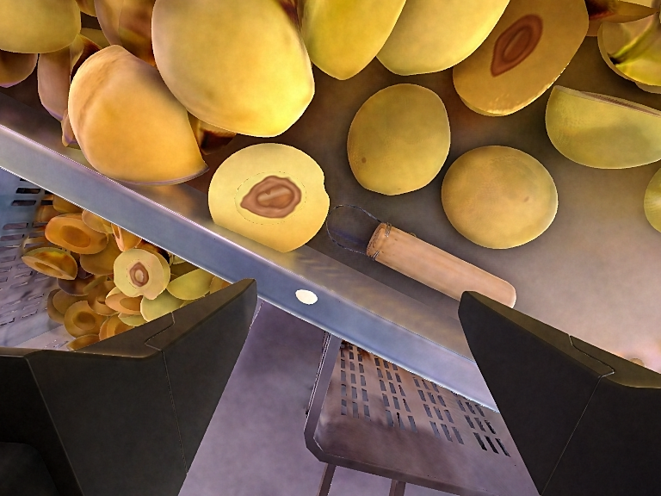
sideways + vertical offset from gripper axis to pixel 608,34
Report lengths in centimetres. It's 12.1 centimetres right and 10.2 centimetres up.
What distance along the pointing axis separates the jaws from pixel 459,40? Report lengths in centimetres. About 5.9 centimetres, forward only.
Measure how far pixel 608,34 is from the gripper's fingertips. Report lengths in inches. Roughly 6.9 inches.
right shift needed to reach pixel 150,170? Nope
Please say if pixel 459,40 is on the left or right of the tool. Right, that's it.
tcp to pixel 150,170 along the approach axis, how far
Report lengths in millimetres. It's 44 millimetres.
